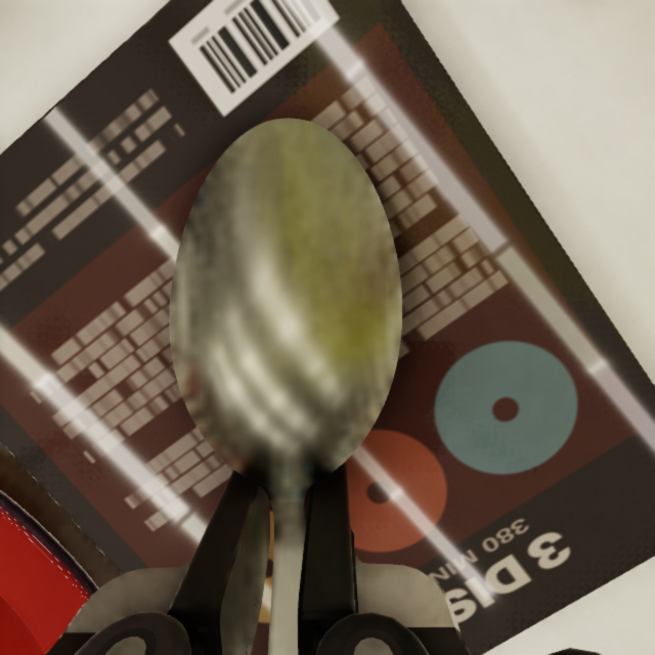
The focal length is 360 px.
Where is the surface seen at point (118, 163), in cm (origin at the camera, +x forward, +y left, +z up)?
(8.1, 4.7, 3.7)

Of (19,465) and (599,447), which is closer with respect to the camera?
(599,447)

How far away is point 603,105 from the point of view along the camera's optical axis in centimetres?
9.5

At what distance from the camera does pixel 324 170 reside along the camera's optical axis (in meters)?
0.066

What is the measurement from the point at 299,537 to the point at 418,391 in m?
0.042

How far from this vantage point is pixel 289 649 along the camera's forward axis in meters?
0.085

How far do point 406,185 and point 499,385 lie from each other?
0.168 feet

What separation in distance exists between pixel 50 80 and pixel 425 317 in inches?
4.55

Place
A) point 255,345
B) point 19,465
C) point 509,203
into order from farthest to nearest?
point 19,465 > point 509,203 > point 255,345

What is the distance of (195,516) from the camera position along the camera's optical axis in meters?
0.094

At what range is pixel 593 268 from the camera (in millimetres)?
101

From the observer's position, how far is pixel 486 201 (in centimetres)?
8.0

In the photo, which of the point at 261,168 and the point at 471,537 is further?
the point at 471,537

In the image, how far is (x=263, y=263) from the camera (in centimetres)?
6.0

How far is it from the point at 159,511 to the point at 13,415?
44 mm

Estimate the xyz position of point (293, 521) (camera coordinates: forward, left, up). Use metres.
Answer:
(0.077, 0.007, -0.041)

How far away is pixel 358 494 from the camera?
0.302 feet
